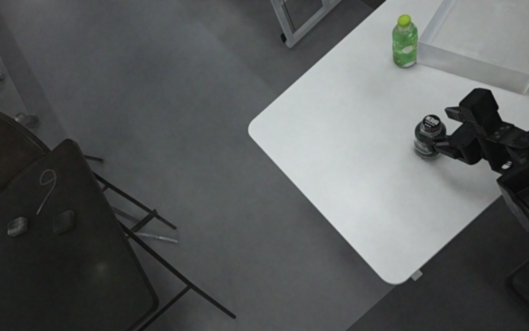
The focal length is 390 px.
For this image, determine the depth of the grey block at pixel (13,228). (Unit: millimeters)

1339 mm

the green bottle at pixel (406,49) how wide
(Unit: millimeters)

59 mm

What's the depth to the green bottle at pixel (406,49)? (Unit: millimeters)

987 mm

